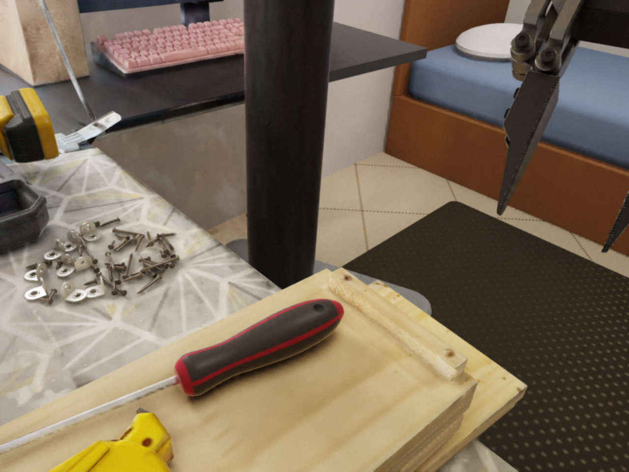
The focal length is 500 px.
Input: The board at pixel [455, 424] vs the pink keyboard at pixel [125, 60], which is nearer the lens? Return JSON.
Output: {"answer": "board"}
Input: distance the spot at pixel [324, 80] and the pink keyboard at pixel [125, 60]
(in cm) Return JSON.
Output: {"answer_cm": 43.0}
Input: Does the camera see the spot at pixel [518, 195] from a shorter distance than the spot at pixel [324, 80]? Return JSON.
Output: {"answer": false}
